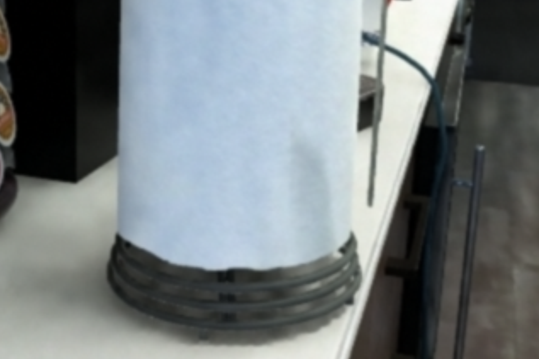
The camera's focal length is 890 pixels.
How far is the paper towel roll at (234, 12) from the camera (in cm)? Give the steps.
True size ≈ 14.1 cm
Opposite edges: (120, 10), (362, 15)
Size in pixels = √((362 − 120)² + (15 − 10)²) = 242 px
Depth = focal length × true size / size in pixels = 890 × 14.1 / 242 = 51.9 cm
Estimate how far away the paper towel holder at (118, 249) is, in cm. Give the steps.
True size ≈ 15.7 cm
Opposite edges: (110, 287), (360, 283)
Size in pixels = √((360 − 110)² + (287 − 283)²) = 250 px
Depth = focal length × true size / size in pixels = 890 × 15.7 / 250 = 55.9 cm
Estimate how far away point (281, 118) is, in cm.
49.4
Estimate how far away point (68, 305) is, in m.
0.55
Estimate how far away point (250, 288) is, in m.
0.51
